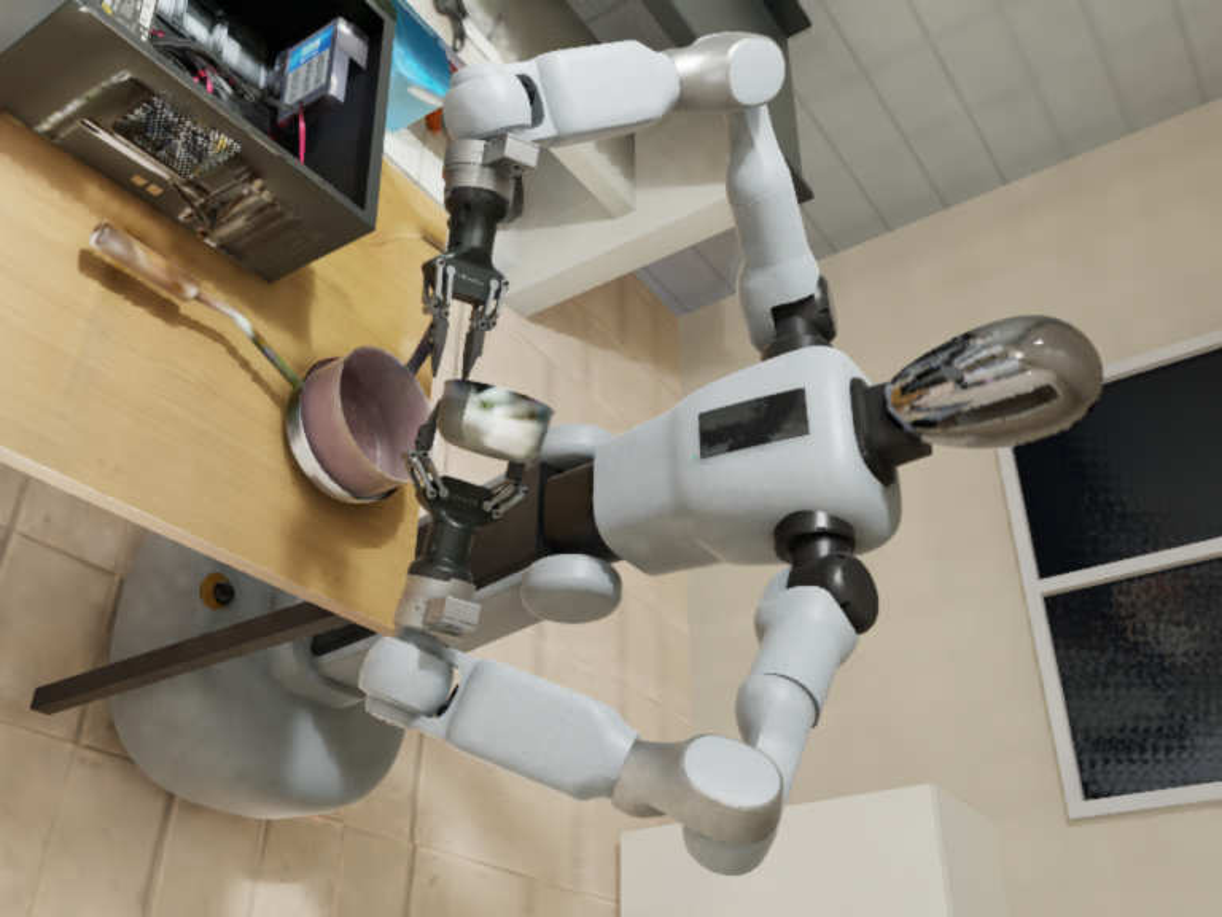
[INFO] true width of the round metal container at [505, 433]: 12 centimetres
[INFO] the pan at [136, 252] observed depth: 127 centimetres
